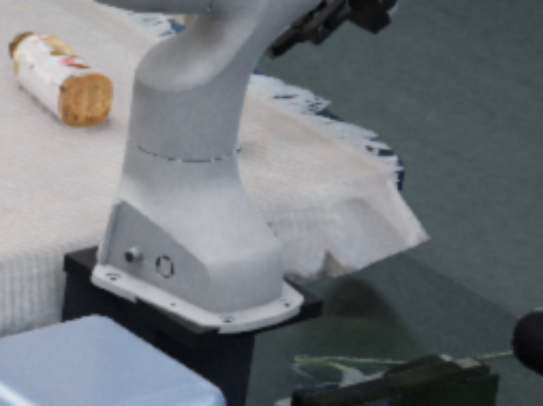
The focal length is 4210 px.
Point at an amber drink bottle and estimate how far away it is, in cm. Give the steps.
Position in the image: (37, 52)
Edges: (42, 102), (80, 55)
Apparent span = √((80 − 42)² + (102 − 55)²) = 60 px
True span ≈ 6.6 cm
Distance from the camera = focal length × true span ÷ apparent span = 4210 × 6.6 ÷ 60 = 463.1 cm
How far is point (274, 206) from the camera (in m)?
4.457
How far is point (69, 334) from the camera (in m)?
4.045
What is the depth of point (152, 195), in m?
4.171
